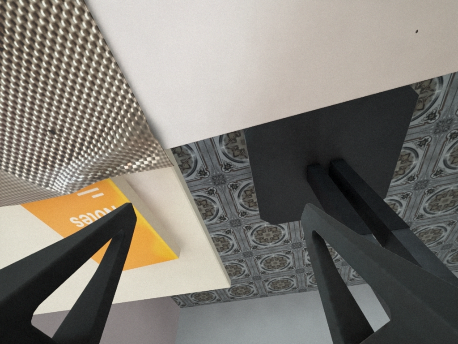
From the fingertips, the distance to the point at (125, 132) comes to 12.3 centimetres.
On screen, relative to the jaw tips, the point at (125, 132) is higher.
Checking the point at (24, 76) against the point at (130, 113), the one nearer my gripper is the point at (130, 113).
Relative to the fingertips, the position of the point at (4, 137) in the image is higher.
